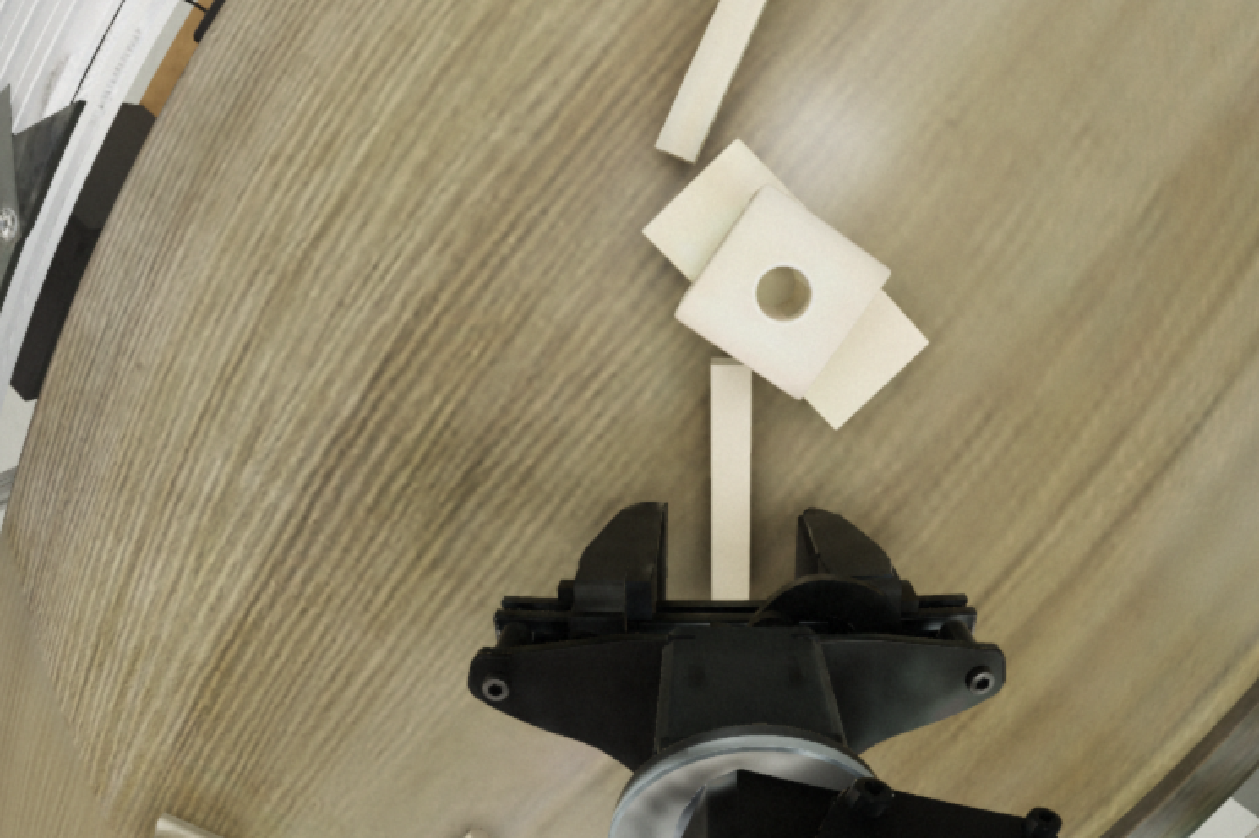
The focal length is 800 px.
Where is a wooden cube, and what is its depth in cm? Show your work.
Location: (830, 298)
Opposite edges: (735, 357), (828, 224)
Span in pixels = √((828 − 735)² + (357 − 224)²) = 162 px
Actual span ≈ 3.0 cm
Distance = focal length × actual span / span in pixels = 800 × 3.0 / 162 = 14.8 cm
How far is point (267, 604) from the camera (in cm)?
22.6
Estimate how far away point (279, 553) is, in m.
0.222
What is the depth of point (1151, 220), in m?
0.198
